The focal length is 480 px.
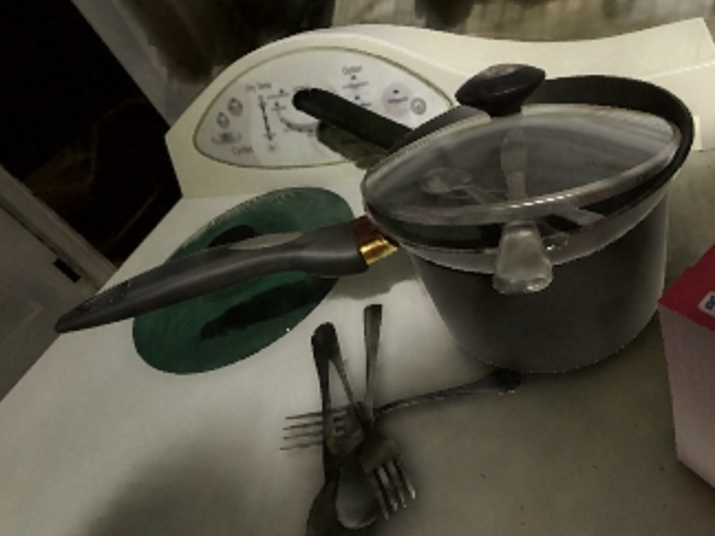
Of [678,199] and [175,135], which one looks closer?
[678,199]

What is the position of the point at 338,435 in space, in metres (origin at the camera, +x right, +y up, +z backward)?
(-0.003, -0.110, -0.375)

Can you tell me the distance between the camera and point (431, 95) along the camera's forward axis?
1.570 feet

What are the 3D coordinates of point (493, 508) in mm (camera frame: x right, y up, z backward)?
(85, -134, -297)

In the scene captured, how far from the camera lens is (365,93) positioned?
515 mm

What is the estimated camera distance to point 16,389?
574mm

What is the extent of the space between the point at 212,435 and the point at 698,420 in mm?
341

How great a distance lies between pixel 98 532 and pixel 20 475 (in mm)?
113

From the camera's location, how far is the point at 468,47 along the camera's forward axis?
1.580ft

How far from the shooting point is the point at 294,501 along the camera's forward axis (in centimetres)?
36.1

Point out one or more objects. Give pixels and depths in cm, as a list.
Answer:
- black frying pan [321, 243]: 27.2 cm
- fork [502, 376]: 34.0 cm
- glass lid [557, 146]: 21.1 cm

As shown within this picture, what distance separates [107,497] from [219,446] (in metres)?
0.09

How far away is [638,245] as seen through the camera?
0.24 m

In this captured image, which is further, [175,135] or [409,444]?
[175,135]

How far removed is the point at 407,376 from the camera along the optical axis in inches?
14.90

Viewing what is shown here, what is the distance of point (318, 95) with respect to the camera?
44.3 centimetres

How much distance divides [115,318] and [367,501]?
179 millimetres
